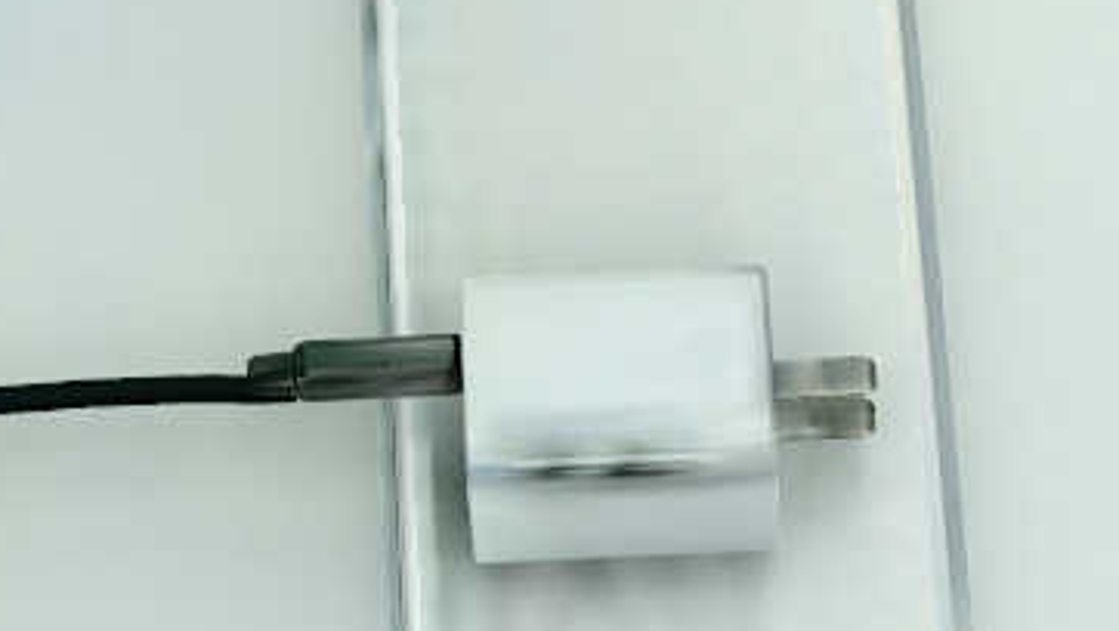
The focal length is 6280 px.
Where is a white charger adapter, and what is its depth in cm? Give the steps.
Position in the image: (570, 453)
Endpoints: (664, 269), (677, 553)
Size in pixels = √((677 - 664)² + (553 - 269)²) = 284 px
True size ≈ 4.3 cm
Distance from the camera = focal length × true size / size in pixels = 6280 × 4.3 / 284 = 95.1 cm
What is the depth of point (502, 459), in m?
0.92
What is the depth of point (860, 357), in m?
0.94
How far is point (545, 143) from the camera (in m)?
0.99
